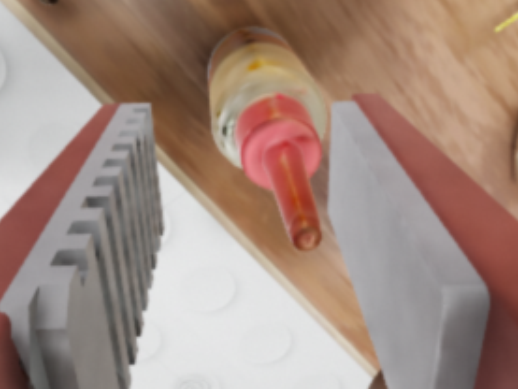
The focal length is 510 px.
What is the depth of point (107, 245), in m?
0.044
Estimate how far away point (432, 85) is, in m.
0.235
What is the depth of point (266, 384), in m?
0.952
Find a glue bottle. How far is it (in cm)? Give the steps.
Location: (264, 66)
Opposite edges: (210, 108), (310, 75)
Size in the image = √((310 − 210)² + (108 − 75)²) = 105 px
Real size ≈ 3.5 cm
Distance = focal length × real size ÷ size in the image = 510 × 3.5 ÷ 105 = 17.0 cm
